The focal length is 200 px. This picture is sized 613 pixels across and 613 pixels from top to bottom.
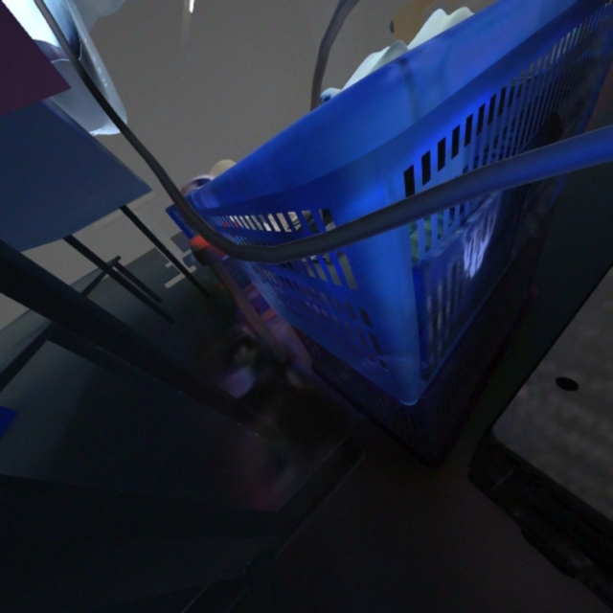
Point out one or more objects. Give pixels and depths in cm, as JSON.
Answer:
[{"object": "blue plastic basket", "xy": [364, 133], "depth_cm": 6.4}, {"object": "crate", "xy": [528, 256], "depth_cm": 40.5}, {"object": "cord", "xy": [479, 186], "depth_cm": 2.8}]

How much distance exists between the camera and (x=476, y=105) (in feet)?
0.398

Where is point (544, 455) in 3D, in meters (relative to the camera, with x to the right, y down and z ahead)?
(0.137, 0.086, 0.117)

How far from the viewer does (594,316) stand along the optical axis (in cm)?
15.2

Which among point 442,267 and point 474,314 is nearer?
point 442,267

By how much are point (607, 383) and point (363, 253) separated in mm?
174

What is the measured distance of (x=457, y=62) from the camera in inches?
2.84

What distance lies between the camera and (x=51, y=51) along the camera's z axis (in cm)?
19.4

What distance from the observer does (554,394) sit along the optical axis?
13.2cm

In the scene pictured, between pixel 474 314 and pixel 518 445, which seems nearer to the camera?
pixel 518 445

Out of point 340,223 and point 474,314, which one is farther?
point 474,314

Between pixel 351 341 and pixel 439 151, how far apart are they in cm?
27.3

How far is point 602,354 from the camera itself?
0.446 feet

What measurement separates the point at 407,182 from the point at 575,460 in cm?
27.8

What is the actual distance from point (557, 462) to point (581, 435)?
22 millimetres

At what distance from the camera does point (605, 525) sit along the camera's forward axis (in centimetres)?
10.1

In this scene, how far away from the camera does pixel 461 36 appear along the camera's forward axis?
0.070 metres

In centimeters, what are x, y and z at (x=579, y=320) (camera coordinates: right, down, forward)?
(20.9, 1.1, 15.4)
